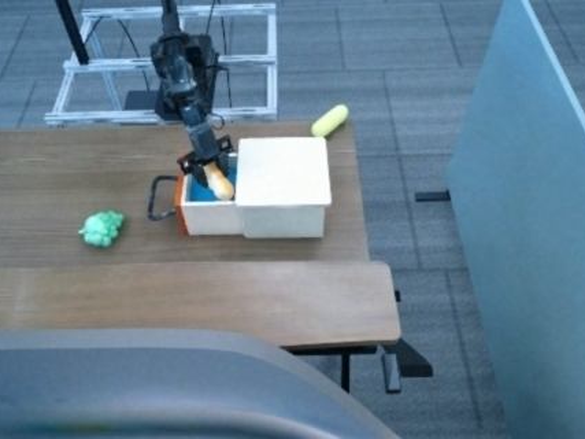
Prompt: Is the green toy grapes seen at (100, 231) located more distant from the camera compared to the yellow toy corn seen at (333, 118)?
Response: No.

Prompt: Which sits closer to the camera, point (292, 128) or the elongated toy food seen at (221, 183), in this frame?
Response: elongated toy food seen at (221, 183)

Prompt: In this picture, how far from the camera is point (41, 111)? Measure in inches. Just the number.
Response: 87.3

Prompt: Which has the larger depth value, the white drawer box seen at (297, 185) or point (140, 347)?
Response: white drawer box seen at (297, 185)

